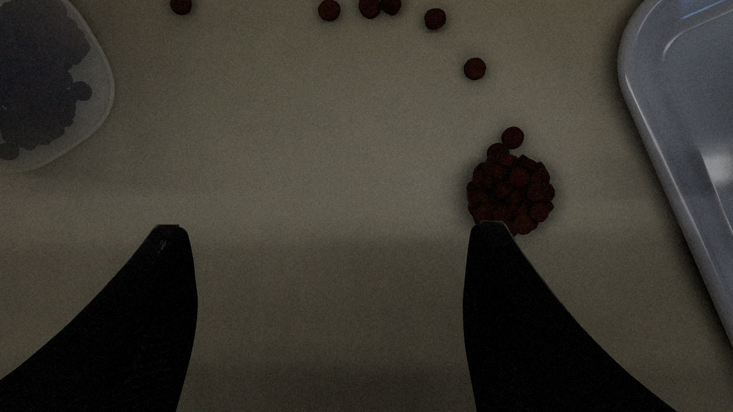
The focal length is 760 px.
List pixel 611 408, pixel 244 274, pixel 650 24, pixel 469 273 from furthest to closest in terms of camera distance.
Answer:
1. pixel 244 274
2. pixel 650 24
3. pixel 469 273
4. pixel 611 408

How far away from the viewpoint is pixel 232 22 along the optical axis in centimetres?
28.1

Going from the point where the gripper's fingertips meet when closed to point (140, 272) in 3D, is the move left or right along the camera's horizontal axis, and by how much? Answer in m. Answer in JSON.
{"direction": "left", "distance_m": 0.031}

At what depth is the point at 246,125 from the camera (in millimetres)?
281

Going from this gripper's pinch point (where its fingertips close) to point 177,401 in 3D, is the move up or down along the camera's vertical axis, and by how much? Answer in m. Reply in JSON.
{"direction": "down", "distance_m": 0.025}

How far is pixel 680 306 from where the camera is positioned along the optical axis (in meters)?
0.268

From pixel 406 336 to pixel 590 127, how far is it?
10.0 centimetres

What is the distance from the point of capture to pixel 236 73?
0.281 metres

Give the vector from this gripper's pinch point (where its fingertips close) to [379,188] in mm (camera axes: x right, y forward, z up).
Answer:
(11, 131, 17)

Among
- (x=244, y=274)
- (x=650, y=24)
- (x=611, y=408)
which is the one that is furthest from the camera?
(x=244, y=274)

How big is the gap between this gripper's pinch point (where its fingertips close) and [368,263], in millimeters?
132

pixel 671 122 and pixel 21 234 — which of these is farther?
pixel 21 234

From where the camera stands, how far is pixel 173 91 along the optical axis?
0.283 meters

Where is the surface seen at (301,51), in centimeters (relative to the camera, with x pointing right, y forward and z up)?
(-2.4, 27.9, 5.7)

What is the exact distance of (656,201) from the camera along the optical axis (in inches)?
10.57

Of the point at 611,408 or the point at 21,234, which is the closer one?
the point at 611,408

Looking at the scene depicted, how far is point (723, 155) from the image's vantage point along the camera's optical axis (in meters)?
0.262

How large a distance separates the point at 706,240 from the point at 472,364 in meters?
0.149

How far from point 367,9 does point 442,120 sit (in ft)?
0.158

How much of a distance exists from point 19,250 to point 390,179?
0.475 ft

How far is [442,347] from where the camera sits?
0.905 ft

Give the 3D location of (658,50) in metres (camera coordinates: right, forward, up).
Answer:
(0.102, 0.263, 0.054)

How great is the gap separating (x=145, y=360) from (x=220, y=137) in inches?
6.75

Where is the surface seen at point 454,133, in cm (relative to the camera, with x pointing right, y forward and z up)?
(3.2, 27.4, 2.6)

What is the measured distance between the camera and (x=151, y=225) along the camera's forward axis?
28.5cm

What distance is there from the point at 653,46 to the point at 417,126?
8.6 centimetres

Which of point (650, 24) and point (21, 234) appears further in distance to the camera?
point (21, 234)
